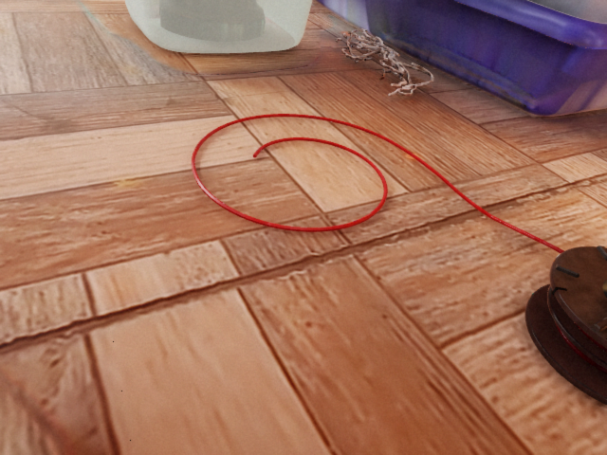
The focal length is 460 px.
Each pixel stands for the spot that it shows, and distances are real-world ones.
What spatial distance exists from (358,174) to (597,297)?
11.9 cm

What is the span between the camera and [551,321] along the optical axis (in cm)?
16.5

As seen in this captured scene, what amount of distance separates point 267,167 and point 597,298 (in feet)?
0.483

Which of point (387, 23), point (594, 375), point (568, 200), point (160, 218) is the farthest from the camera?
point (387, 23)

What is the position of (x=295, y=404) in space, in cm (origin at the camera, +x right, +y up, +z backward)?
(-0.2, -5.0, -13.2)

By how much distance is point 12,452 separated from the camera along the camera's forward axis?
11.2 centimetres

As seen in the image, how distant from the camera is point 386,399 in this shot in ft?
0.449

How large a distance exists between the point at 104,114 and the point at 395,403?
0.208 m

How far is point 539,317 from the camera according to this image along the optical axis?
0.166 m

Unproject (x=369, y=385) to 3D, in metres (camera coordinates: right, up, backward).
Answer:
(0.020, -0.048, -0.140)

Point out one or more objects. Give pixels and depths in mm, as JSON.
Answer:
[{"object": "tangled strands", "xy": [360, 58], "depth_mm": 360}]

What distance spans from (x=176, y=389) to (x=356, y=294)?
0.070 m

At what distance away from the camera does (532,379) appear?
149 mm

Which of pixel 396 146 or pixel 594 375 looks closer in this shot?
pixel 594 375

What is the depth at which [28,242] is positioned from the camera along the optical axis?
0.167m

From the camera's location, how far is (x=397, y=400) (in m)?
0.137

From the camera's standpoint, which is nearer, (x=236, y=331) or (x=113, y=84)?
(x=236, y=331)

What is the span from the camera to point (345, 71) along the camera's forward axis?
1.151ft
